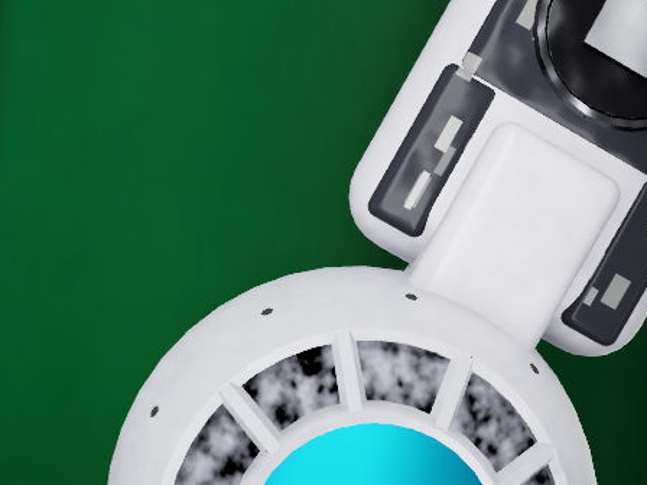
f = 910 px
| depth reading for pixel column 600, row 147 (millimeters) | 116 |
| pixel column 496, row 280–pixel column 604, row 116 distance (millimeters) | 25 |
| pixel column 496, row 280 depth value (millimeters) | 113 |
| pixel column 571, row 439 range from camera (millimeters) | 107 |
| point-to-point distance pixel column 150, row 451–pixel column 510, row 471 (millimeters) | 41 |
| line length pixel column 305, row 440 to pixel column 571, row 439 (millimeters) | 34 |
